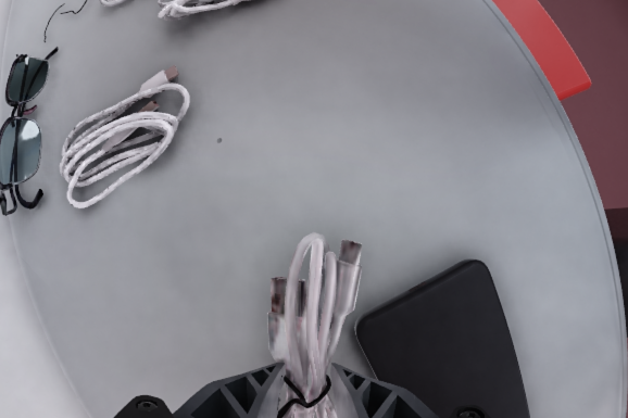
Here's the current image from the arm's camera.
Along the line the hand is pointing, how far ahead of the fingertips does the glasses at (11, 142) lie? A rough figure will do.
3 cm
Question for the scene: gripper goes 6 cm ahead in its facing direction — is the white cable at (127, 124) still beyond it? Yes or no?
no
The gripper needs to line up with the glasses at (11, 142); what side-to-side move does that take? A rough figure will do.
21 cm left
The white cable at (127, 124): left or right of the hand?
left
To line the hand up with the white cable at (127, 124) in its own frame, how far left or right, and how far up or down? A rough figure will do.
10 cm left, 11 cm up
